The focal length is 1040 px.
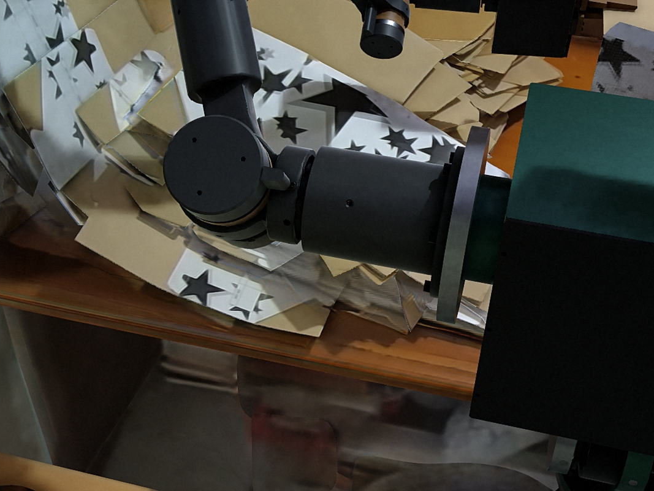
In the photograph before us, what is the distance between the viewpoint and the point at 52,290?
4.460 feet

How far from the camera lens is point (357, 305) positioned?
134.5cm

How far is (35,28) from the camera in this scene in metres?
1.291

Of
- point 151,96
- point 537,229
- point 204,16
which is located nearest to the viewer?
point 537,229

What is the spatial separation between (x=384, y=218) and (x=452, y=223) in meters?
0.068

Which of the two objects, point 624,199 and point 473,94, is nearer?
point 624,199

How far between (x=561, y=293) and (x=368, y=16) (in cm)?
53.6

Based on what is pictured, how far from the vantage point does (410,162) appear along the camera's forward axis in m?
0.871

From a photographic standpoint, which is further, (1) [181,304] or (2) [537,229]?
(1) [181,304]

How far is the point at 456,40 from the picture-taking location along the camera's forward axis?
152.3 cm

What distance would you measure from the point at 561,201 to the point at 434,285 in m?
0.134

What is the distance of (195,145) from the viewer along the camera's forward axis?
850mm

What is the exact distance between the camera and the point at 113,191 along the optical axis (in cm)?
133.9

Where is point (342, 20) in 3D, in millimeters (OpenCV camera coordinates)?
(22, -313, 1453)

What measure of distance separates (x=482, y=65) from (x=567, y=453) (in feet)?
2.350

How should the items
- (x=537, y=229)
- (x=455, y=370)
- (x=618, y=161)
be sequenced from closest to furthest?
(x=537, y=229) → (x=618, y=161) → (x=455, y=370)

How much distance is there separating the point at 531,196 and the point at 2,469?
2.407 feet

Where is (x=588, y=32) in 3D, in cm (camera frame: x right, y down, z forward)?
(44.3, -36.1, 177.7)

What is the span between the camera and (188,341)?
52.27 inches

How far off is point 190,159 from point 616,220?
1.107 ft

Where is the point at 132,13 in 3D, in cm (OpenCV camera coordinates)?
(-27.7, -33.0, 147.5)

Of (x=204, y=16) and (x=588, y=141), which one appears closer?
(x=588, y=141)

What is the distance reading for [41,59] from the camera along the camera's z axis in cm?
128.7
